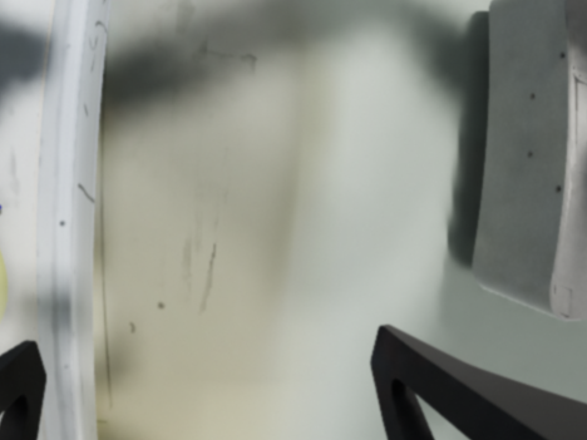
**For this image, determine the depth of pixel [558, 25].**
48.9 centimetres

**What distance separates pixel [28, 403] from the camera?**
8.9 centimetres

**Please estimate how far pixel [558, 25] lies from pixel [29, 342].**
64.3 centimetres

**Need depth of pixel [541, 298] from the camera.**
52.1 centimetres

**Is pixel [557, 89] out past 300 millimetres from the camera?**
yes

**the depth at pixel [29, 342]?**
9.5 centimetres

